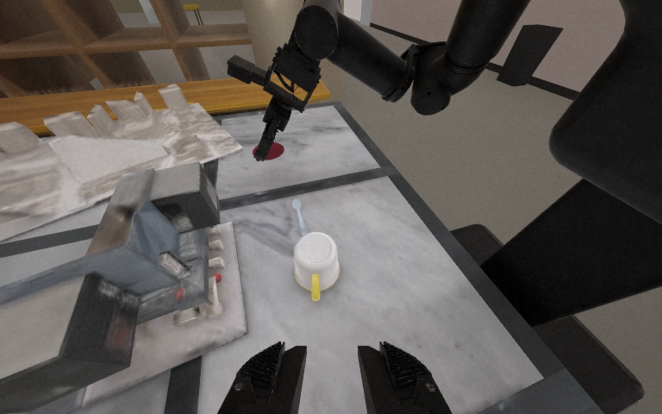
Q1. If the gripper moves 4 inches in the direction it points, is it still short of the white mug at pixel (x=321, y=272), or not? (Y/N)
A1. Y

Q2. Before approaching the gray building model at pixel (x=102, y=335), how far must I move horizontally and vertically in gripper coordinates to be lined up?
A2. Left 11.1 inches, down 1.3 inches

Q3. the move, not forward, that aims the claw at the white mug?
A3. Left 0.7 inches, up 0.3 inches

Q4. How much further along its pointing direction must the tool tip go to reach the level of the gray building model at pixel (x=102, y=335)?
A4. ~3.2 inches

